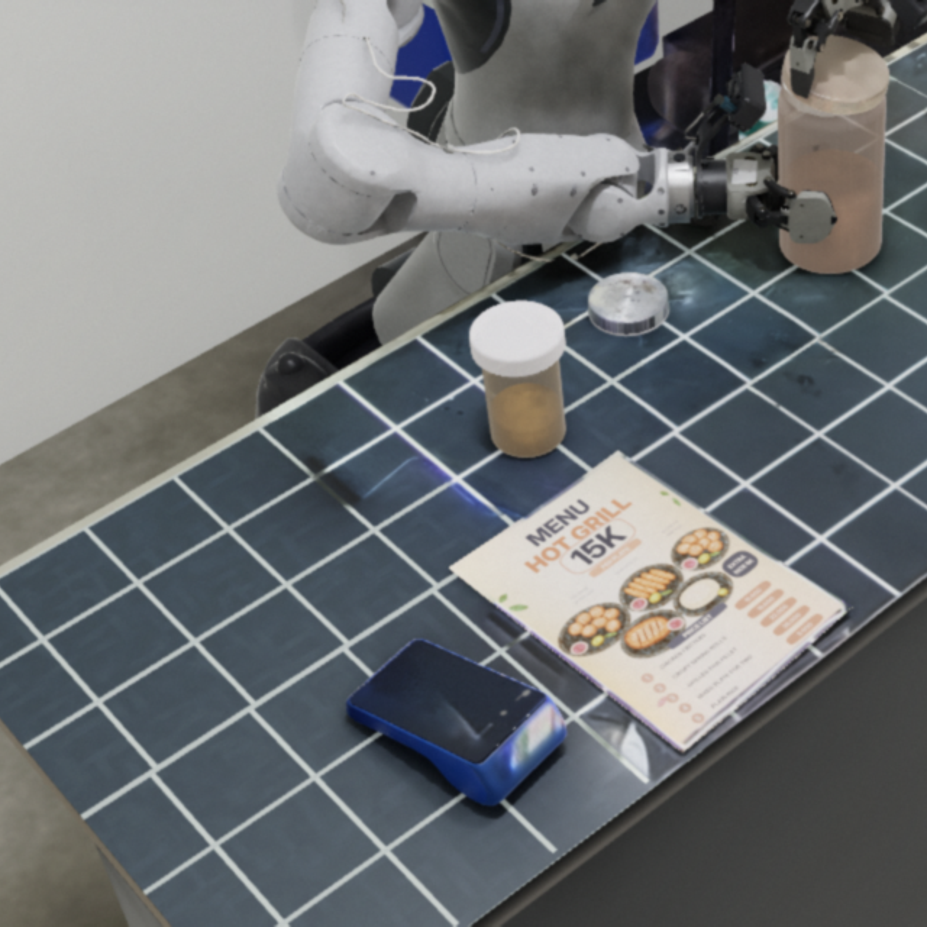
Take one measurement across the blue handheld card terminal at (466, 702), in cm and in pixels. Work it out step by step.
Actual span ≈ 9.3 cm
Endpoints: (428, 758), (489, 669)
Apparent span = √((489 - 428)² + (758 - 669)²) = 108 px
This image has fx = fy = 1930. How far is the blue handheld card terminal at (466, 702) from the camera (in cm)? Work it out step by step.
Distance from the camera = focal length × actual span / apparent span = 1930 × 9.3 / 108 = 166.2 cm
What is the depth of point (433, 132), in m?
2.477
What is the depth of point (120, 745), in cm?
164.4
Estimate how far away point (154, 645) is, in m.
1.724
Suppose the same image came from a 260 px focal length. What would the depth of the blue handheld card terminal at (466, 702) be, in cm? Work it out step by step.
Distance from the camera = focal length × actual span / apparent span = 260 × 9.3 / 108 = 22.4 cm
